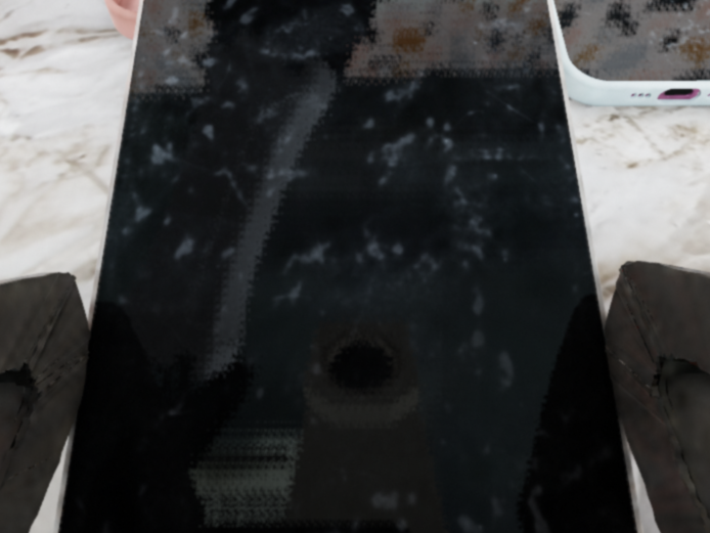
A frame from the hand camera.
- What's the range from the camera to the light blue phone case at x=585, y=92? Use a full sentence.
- Seen from the camera, the light blue phone case at x=585, y=92 lies at a depth of 0.177 metres.
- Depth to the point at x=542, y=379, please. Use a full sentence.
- Looking through the camera, the point at x=542, y=379 is about 0.074 metres away.
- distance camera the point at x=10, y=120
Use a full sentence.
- From where the picture was taken, the point at x=10, y=120 is about 0.179 metres away.
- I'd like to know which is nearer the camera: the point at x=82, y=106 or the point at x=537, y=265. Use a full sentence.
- In this photo, of the point at x=82, y=106 and the point at x=537, y=265, the one closer to the camera is the point at x=537, y=265.
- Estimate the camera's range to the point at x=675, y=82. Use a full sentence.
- The range from the camera to the point at x=675, y=82 is 0.174 metres.
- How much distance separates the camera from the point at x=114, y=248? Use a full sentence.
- The range from the camera to the point at x=114, y=248 is 0.082 metres.
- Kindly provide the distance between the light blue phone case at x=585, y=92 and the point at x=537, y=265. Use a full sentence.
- As the crow flies, the light blue phone case at x=585, y=92 to the point at x=537, y=265 is 0.122 metres.
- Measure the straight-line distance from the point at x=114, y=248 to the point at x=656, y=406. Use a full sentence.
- The distance separating the point at x=114, y=248 and the point at x=656, y=406 is roughly 0.073 metres.
